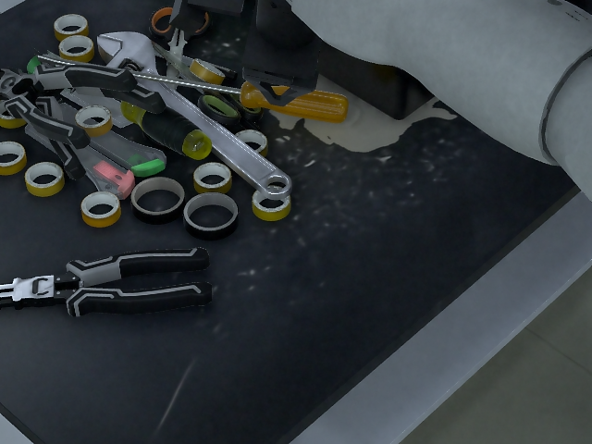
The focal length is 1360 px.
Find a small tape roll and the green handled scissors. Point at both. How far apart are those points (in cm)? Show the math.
Small tape roll: pixel (82, 57), depth: about 139.2 cm
Green handled scissors: pixel (238, 108), depth: about 131.9 cm
Difference in the image plane: about 17.3 cm
Depth difference = 139.2 - 131.9 = 7.3 cm
Straight-line distance = sqrt(difference in the image plane^2 + depth difference^2) = sqrt(17.3^2 + 7.3^2) = 18.8 cm
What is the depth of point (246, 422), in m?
1.080
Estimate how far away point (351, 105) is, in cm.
135.0
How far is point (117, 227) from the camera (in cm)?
123.3
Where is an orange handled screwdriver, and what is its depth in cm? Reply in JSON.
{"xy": [325, 110], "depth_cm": 131.2}
